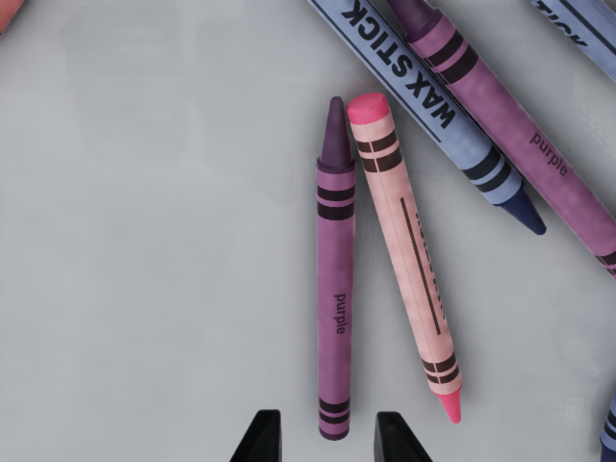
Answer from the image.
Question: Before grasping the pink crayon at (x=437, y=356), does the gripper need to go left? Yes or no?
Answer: no

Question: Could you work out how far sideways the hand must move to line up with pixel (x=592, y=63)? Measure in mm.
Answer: right by 51

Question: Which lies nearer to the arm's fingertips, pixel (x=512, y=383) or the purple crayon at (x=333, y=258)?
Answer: purple crayon at (x=333, y=258)

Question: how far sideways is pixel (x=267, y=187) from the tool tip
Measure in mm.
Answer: left by 13

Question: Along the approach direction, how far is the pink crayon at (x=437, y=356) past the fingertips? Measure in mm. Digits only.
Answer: 35

